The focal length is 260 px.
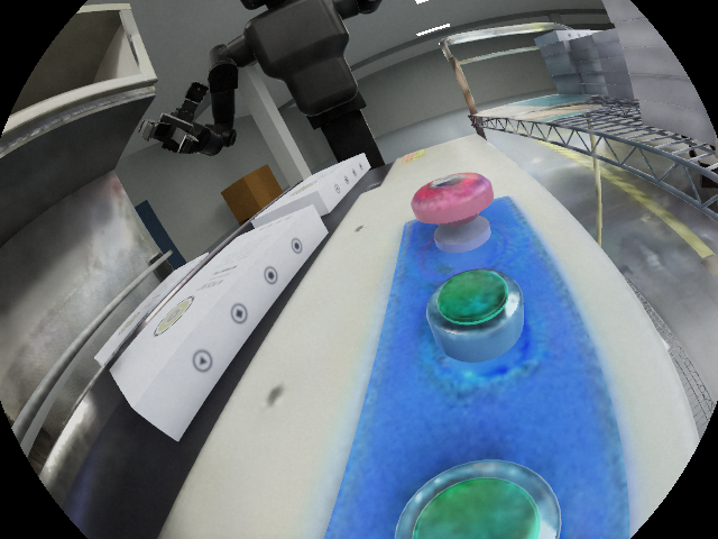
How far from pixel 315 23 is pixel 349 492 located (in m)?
0.810

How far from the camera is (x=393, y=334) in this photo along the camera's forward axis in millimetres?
92

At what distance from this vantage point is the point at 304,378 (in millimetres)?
92

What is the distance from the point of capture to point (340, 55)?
0.543 meters

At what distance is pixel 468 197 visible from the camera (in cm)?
9.6

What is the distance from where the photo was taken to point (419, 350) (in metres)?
0.081

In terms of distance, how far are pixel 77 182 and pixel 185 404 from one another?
0.853 meters

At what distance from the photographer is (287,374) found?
9.8 centimetres

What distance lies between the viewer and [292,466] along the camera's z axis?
0.062m

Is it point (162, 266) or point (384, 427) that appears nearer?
point (384, 427)

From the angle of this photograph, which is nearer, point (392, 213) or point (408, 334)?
point (408, 334)

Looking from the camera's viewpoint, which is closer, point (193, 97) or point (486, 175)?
point (486, 175)

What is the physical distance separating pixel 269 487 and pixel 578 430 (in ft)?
0.275

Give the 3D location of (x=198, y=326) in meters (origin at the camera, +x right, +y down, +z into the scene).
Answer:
(-0.081, 0.028, 0.113)

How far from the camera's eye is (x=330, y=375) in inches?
3.48

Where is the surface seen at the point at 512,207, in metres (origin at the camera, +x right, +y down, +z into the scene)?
(0.084, -0.034, 0.125)

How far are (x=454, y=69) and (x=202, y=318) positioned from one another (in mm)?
746
